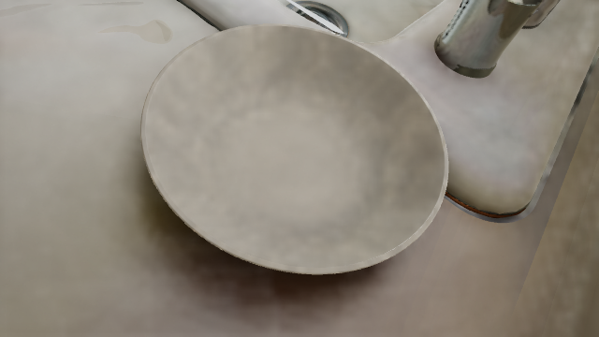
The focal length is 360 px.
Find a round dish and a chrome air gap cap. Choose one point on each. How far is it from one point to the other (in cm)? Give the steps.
Round dish: pixel (303, 147), depth: about 19.3 cm
Chrome air gap cap: pixel (469, 27), depth: about 23.1 cm
Offset in the image plane: about 13.2 cm
Depth offset = 23.1 - 19.3 = 3.8 cm
Distance = sqrt(offset in the image plane^2 + depth offset^2) = sqrt(13.2^2 + 3.8^2) = 13.7 cm
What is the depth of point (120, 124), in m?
0.185
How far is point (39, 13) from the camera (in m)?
0.216
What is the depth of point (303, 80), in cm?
20.8
